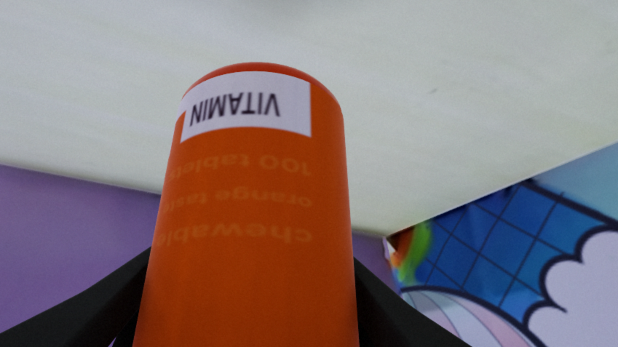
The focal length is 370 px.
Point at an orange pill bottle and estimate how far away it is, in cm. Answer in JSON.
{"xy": [276, 318], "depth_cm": 7.0}
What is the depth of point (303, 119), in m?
0.09
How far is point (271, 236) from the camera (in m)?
0.08
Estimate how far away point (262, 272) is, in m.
0.07
